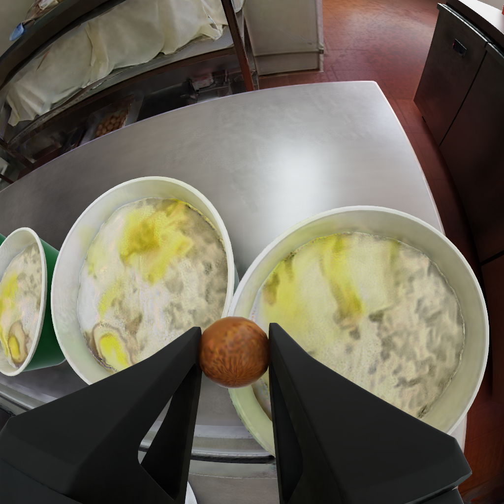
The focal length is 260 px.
1. In the camera on the hand, the food bowl located at (85, 225) is how much up or down from the gripper center line?
up: 0.018 m
2. To get my fingers lined up with the food bowl located at (85, 225), which way and how far do I move sideways?
A: left: 0.139 m B: right: 0.139 m
A
3. gripper pushed 0.072 m where it points... still short of the food bowl located at (85, 225)?
A: No B: Yes
B
